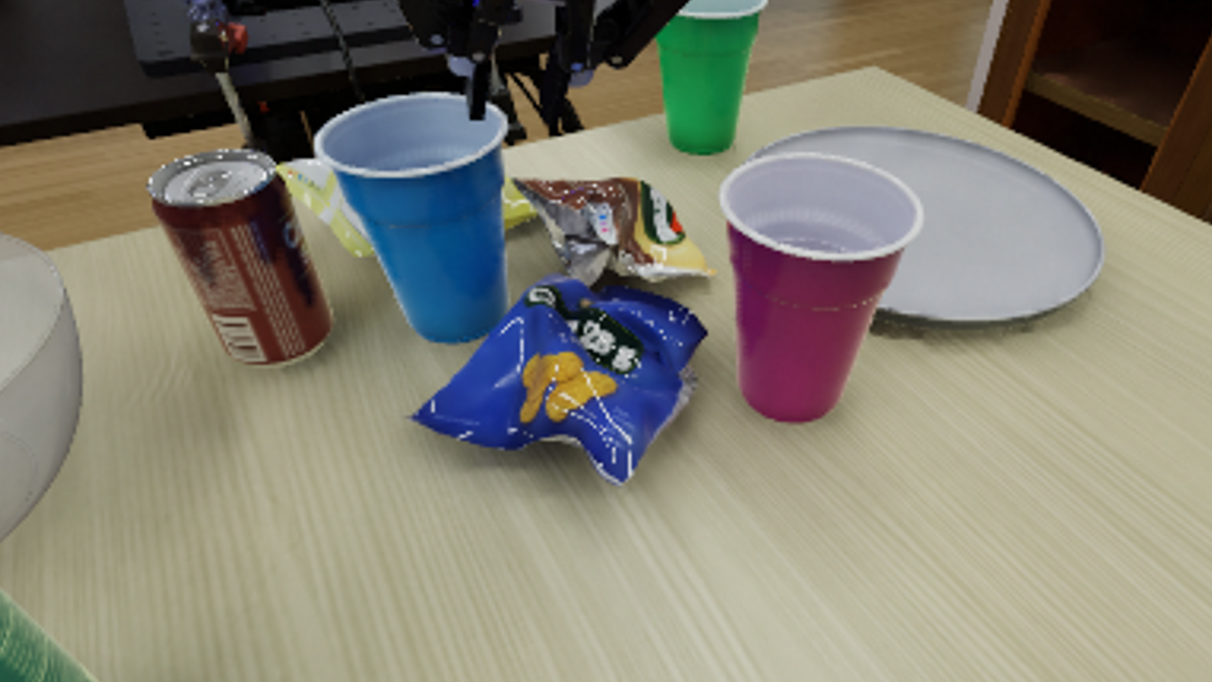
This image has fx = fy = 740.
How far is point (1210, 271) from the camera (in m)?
0.521
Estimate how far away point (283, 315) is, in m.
0.383
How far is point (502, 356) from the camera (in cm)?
37.5
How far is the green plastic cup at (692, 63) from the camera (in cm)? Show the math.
Actual size ≈ 6.8 cm
Endpoints: (660, 56), (745, 76)
Apparent size = √((745 - 660)² + (76 - 56)²) = 87 px
Depth = focal length × actual size / apparent size = 740 × 6.8 / 87 = 57.8 cm
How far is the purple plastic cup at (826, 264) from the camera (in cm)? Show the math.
Actual size ≈ 12.8 cm
Endpoints: (816, 152), (839, 402)
Apparent size = √((839 - 816)² + (402 - 152)²) = 251 px
Depth = focal length × actual size / apparent size = 740 × 12.8 / 251 = 37.7 cm
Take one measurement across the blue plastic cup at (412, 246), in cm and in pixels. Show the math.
Actual size ≈ 12.8 cm
Endpoints: (410, 95), (414, 329)
Apparent size = √((414 - 410)² + (329 - 95)²) = 234 px
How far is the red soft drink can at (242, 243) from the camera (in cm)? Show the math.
Actual size ≈ 11.4 cm
Endpoints: (197, 152), (301, 359)
Apparent size = √((301 - 197)² + (359 - 152)²) = 232 px
Depth = focal length × actual size / apparent size = 740 × 11.4 / 232 = 36.4 cm
